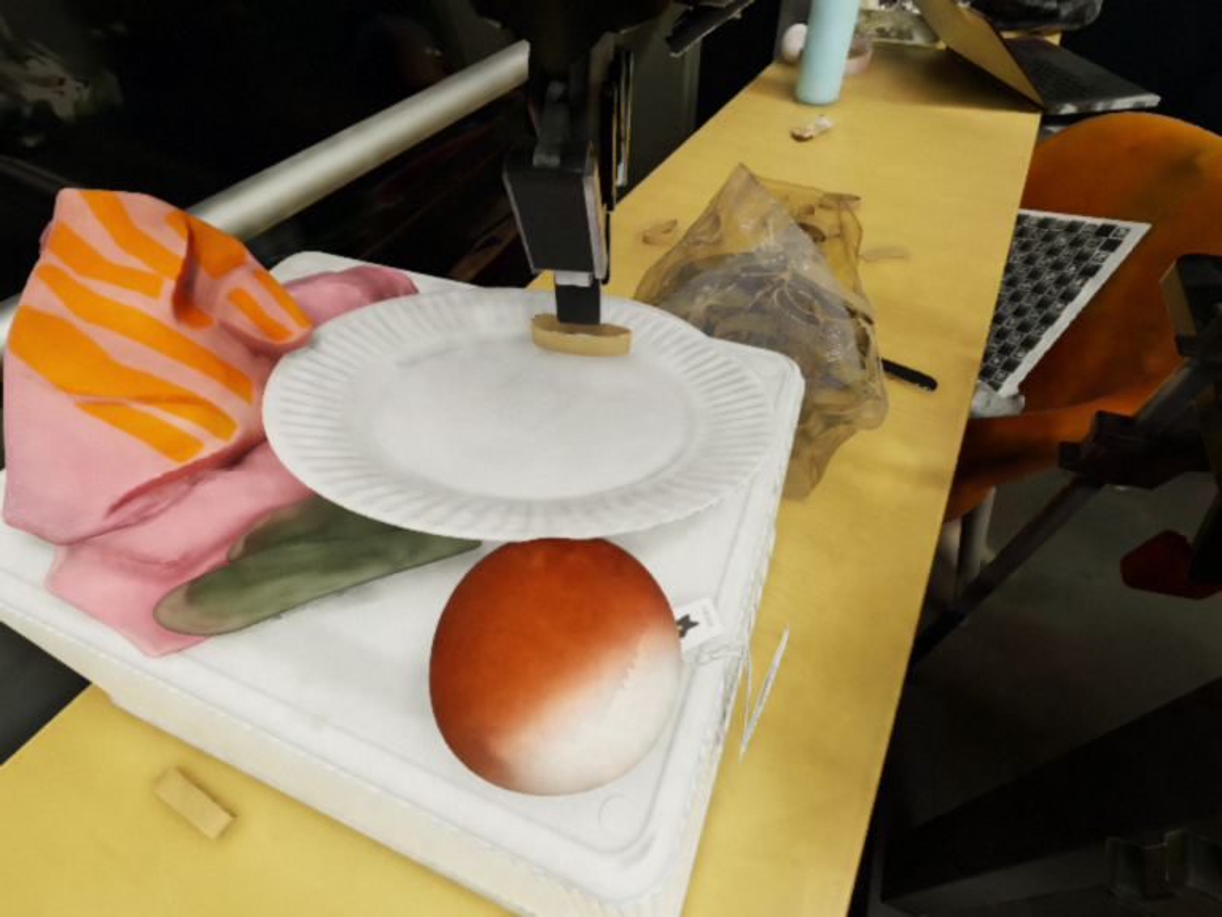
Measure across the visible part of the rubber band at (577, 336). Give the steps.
True size ~ 5.4 cm
Edges: (531, 328), (629, 346)
Size in the image = sqrt((629 - 531)**2 + (346 - 328)**2) = 100 px
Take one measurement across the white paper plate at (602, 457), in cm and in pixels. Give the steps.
True size ~ 21.4 cm
Edges: (262, 414), (776, 414)
Size in the image = 776 - 262 = 514 px
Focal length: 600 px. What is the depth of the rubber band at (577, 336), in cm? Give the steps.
Distance = focal length * true size / size in the image = 600 * 5.4 / 100 = 32.4 cm
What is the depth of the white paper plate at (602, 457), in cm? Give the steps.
Distance = focal length * true size / size in the image = 600 * 21.4 / 514 = 25.0 cm
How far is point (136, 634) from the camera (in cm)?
23.3
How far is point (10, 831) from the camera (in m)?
0.337
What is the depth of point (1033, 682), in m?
1.094
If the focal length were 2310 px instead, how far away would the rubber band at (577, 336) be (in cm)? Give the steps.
Distance = focal length * true size / size in the image = 2310 * 5.4 / 100 = 124.7 cm
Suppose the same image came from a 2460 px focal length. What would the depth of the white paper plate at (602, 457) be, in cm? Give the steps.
Distance = focal length * true size / size in the image = 2460 * 21.4 / 514 = 102.4 cm
